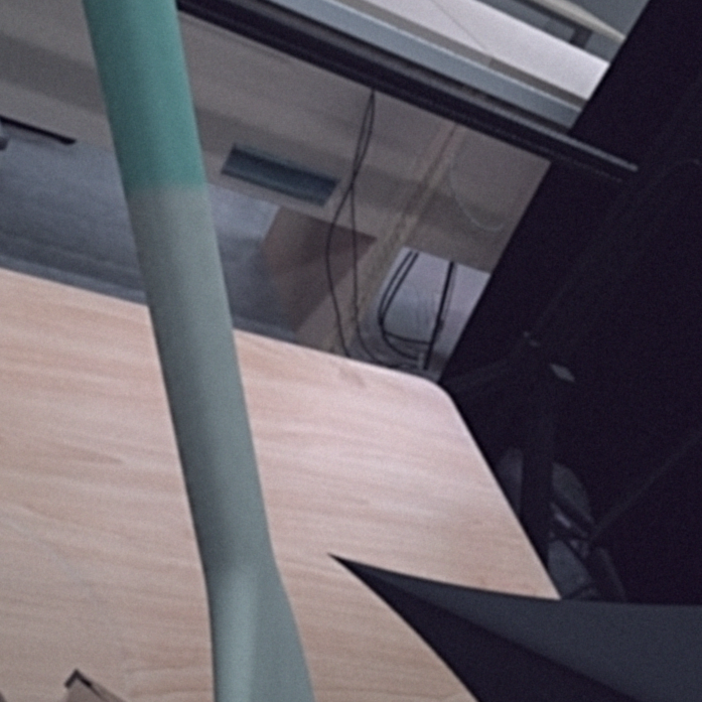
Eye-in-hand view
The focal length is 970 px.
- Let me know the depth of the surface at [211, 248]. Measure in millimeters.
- 94 mm
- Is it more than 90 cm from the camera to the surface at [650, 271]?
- yes
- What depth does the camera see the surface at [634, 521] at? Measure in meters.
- 1.792 m
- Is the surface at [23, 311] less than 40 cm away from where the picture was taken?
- no
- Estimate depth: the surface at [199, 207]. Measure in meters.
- 0.092 m
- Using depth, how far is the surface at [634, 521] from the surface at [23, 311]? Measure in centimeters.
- 138.9 cm
